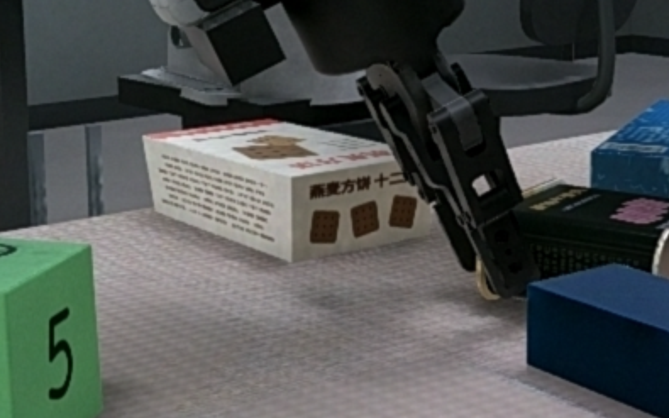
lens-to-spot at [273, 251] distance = 79.6 centimeters
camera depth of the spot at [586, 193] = 73.6 centimeters
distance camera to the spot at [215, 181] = 83.2 centimeters
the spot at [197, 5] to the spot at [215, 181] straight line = 22.9 centimeters
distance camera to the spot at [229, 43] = 60.6 centimeters
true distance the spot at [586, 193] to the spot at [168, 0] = 24.2 centimeters
